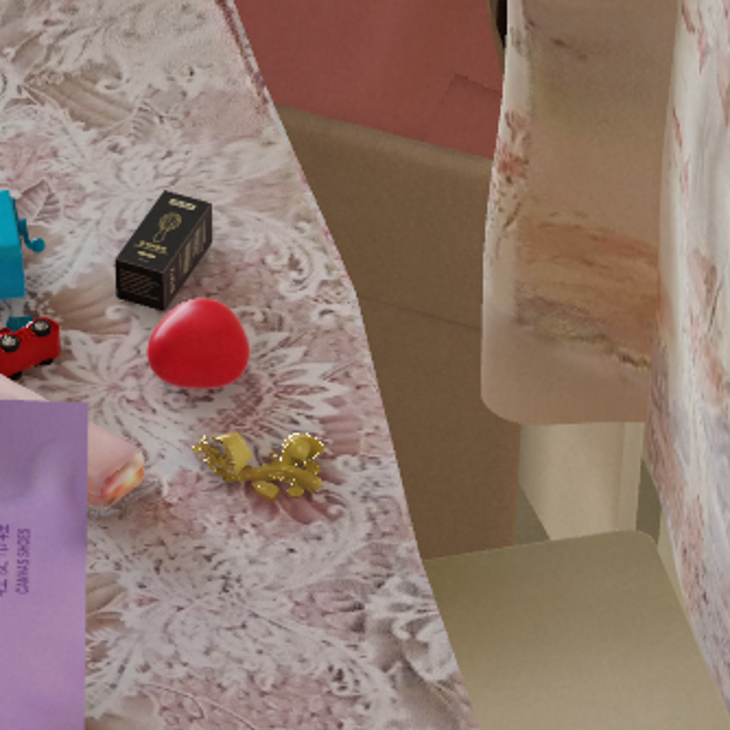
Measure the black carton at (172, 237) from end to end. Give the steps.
Physical size ~ 9.3 cm
Edge pixels: (129, 301), (199, 199)
Size in pixels = sqrt((199 - 129)**2 + (301 - 199)**2) = 124 px
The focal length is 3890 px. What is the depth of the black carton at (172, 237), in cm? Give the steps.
Distance from the camera = focal length * physical size / size in pixels = 3890 * 9.3 / 124 = 291.8 cm
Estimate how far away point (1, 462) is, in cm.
231.2
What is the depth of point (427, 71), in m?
3.244
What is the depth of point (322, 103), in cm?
327.0
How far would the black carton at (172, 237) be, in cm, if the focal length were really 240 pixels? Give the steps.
Distance from the camera = focal length * physical size / size in pixels = 240 * 9.3 / 124 = 18.0 cm
